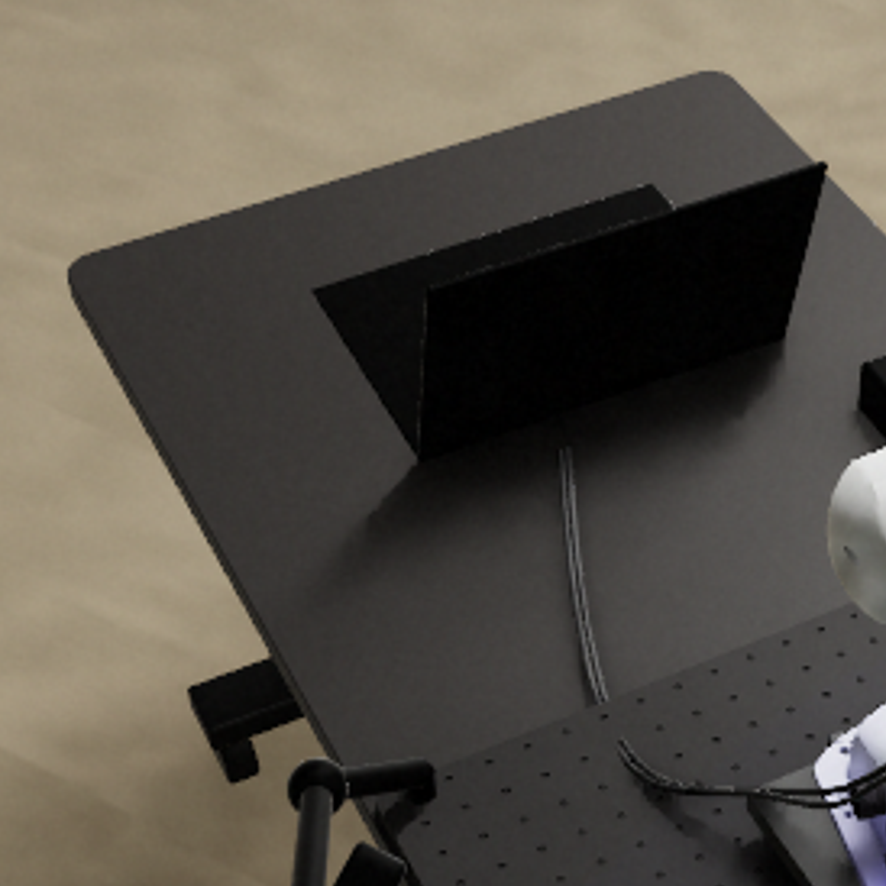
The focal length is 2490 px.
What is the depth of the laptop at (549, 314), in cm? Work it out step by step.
Real size ≈ 39.9 cm
Opposite edges: (366, 376), (811, 227)
Apparent size = √((811 - 366)² + (376 - 227)²) = 469 px
Distance from the camera = focal length · real size / apparent size = 2490 · 39.9 / 469 = 211.8 cm
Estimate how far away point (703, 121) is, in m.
2.378
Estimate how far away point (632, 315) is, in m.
1.988
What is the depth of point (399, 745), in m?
1.786
